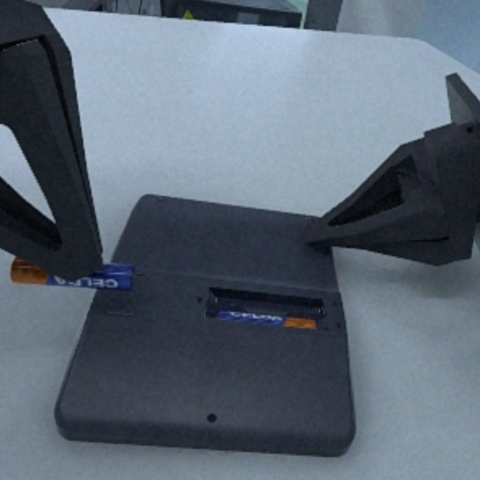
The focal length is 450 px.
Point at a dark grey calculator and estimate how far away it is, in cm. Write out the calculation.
Location: (170, 325)
Edge pixels: (85, 316), (347, 332)
Apparent size = sqrt((347 - 85)**2 + (332 - 316)**2) = 262 px
True size ~ 10.8 cm
Distance from the camera = focal length * true size / apparent size = 450 * 10.8 / 262 = 18.5 cm
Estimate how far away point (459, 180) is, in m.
0.205
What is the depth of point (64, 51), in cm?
15.4
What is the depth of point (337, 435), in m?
0.178
